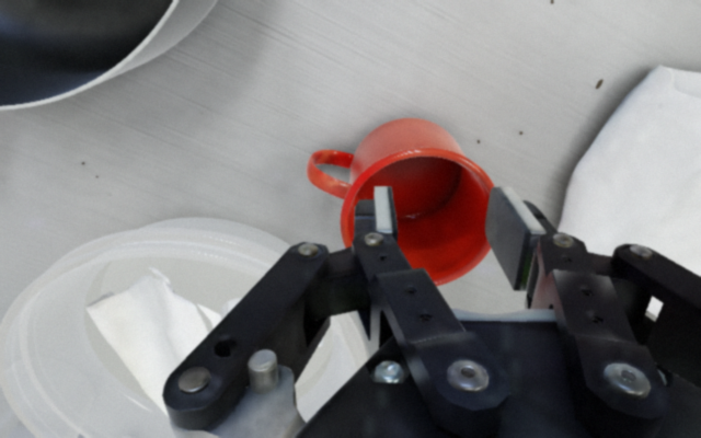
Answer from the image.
How far is the surface at <517, 180> from where the picture was taken? -> ~32.3 centimeters.
Kindly provide the distance between the surface at <519, 35> and the surface at <609, 437>. -> ~26.2 centimeters.
What's the depth to the surface at <519, 35>? -> ~27.6 centimeters.
does the surface at <223, 118> exceed 20 centimeters in distance from the camera
True or false? -> True.
Is the surface at <507, 31> farther from the camera than the surface at <609, 437>, or is it the other way around? -> The surface at <507, 31>.
